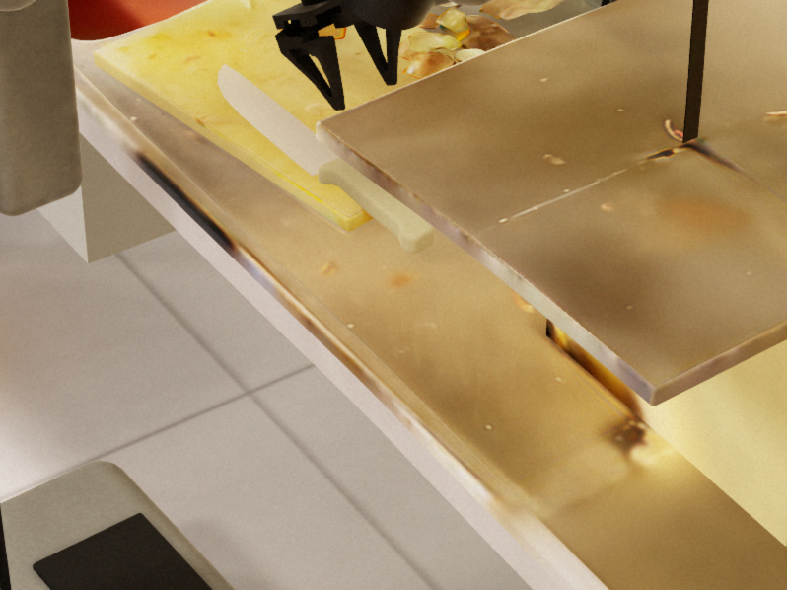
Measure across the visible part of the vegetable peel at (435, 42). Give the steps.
Real size ≈ 5.1 cm
Opposite edges: (409, 42), (458, 42)
Size in the image = 458 - 409 = 49 px
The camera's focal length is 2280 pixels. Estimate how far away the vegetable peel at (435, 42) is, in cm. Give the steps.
Depth = focal length · real size / size in the image = 2280 · 5.1 / 49 = 237.3 cm
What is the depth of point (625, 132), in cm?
177.7
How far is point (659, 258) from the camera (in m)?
1.65
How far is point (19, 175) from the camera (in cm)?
209.5
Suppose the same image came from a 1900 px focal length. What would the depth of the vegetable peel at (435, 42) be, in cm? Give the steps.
Depth = focal length · real size / size in the image = 1900 · 5.1 / 49 = 197.8 cm
